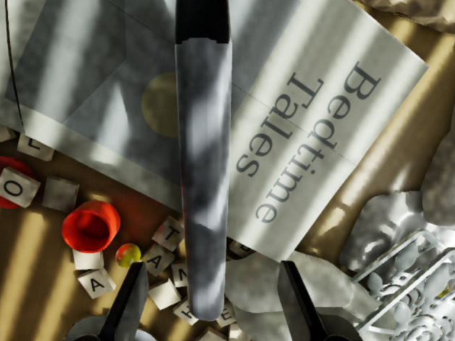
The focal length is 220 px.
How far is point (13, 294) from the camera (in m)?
0.164
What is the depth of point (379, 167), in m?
0.159
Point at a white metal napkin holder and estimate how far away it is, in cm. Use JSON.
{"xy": [450, 310], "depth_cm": 14.0}
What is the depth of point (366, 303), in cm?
15.3
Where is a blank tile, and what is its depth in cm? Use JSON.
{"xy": [65, 191], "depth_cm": 14.2}
